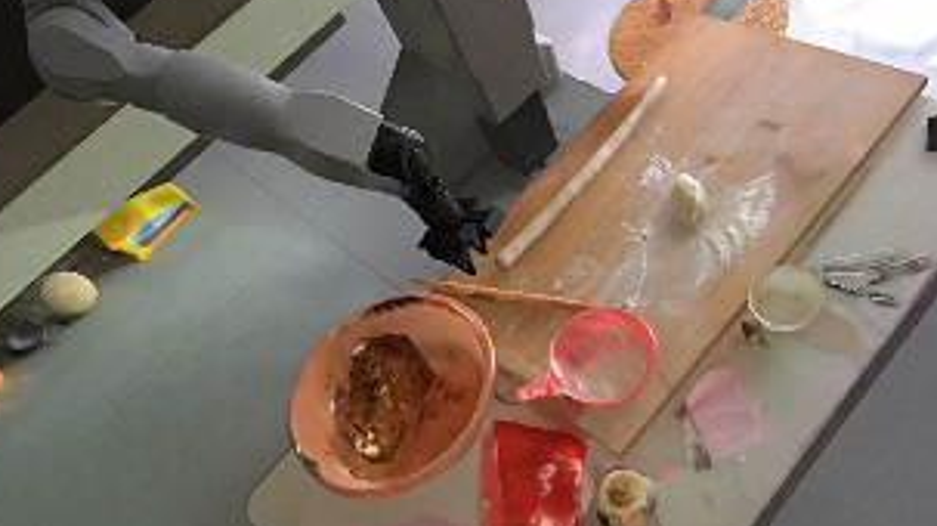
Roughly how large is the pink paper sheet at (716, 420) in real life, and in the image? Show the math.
Actual span ~ 10.8 cm
Edge pixels: (696, 381), (729, 445)
Span in the image = sqrt((729 - 696)**2 + (445 - 381)**2) = 72 px
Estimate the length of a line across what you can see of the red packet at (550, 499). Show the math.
Actual span ~ 12.2 cm
Edge pixels: (501, 496), (580, 502)
Span in the image = sqrt((580 - 501)**2 + (502 - 496)**2) = 79 px
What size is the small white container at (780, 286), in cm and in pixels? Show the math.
Actual span ~ 10.9 cm
Edge pixels: (749, 298), (824, 298)
Span in the image = 824 - 749 = 75 px
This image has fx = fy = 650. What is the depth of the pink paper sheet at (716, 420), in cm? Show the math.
Depth = focal length * actual span / span in the image = 650 * 10.8 / 72 = 97.5 cm
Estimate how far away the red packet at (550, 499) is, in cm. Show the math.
Depth = focal length * actual span / span in the image = 650 * 12.2 / 79 = 100.4 cm
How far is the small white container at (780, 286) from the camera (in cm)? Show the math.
Depth = focal length * actual span / span in the image = 650 * 10.9 / 75 = 94.5 cm
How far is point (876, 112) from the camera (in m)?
1.114
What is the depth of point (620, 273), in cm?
110.8
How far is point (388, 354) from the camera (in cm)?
110.6
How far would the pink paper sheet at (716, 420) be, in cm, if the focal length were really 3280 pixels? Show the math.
Depth = focal length * actual span / span in the image = 3280 * 10.8 / 72 = 492.0 cm
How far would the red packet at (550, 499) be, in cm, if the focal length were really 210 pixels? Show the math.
Depth = focal length * actual span / span in the image = 210 * 12.2 / 79 = 32.4 cm
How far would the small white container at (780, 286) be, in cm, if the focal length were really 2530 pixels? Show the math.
Depth = focal length * actual span / span in the image = 2530 * 10.9 / 75 = 367.7 cm
